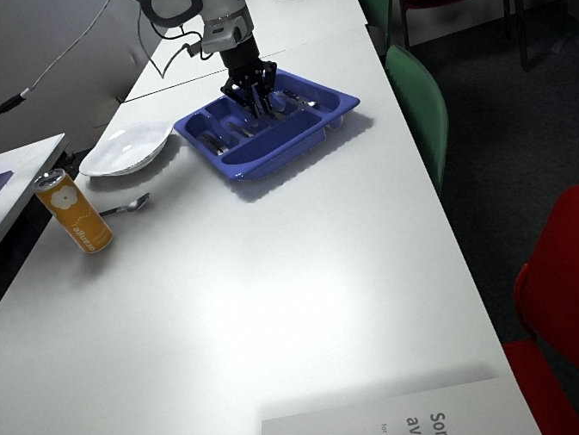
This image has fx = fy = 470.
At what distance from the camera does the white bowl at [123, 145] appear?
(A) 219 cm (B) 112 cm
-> B
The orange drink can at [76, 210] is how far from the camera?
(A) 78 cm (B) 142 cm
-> A
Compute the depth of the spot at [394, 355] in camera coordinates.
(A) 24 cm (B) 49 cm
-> B
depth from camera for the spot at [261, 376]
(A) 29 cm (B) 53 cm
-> B
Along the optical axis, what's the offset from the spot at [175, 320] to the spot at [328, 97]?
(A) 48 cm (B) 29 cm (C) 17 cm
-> B
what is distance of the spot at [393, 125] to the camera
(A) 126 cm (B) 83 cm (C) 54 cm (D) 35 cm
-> B
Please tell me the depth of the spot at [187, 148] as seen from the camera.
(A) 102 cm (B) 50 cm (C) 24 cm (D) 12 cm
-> A
